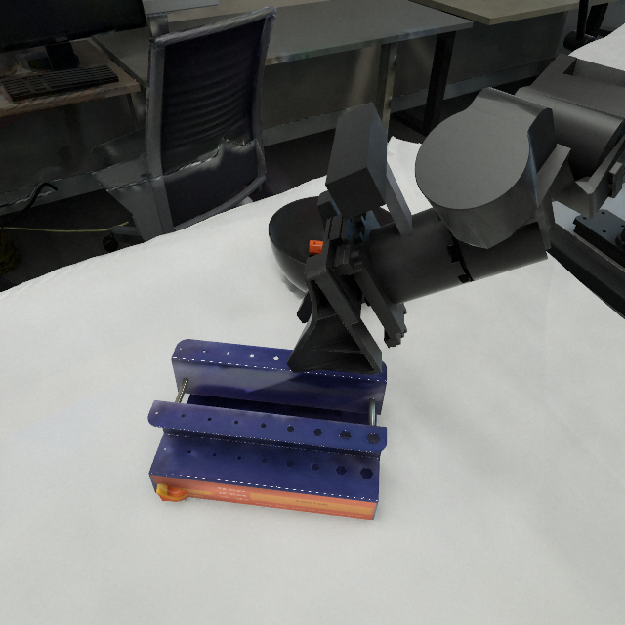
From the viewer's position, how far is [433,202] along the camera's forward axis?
261mm

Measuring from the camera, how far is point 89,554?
0.40 meters

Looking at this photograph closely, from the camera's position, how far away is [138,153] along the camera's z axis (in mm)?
1759

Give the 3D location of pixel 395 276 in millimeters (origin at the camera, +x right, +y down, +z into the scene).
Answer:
(55, -24, 340)

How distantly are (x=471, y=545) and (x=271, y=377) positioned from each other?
0.699 feet

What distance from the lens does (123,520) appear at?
0.42 metres

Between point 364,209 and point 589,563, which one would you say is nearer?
point 364,209

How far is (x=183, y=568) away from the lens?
396mm

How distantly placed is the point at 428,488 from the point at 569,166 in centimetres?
28.6

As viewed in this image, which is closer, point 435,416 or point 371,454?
point 371,454

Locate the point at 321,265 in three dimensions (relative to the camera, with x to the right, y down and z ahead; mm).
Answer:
(6, -29, 314)

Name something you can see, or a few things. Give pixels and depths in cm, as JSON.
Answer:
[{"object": "blue perforated rack", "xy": [239, 430], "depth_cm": 39.4}]

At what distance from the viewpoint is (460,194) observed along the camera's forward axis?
0.26m

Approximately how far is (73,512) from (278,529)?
0.17 metres

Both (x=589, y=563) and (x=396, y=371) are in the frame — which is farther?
(x=396, y=371)

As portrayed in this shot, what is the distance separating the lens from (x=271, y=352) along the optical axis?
1.483 feet

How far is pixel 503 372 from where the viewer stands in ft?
1.80

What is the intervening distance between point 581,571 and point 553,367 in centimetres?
21.7
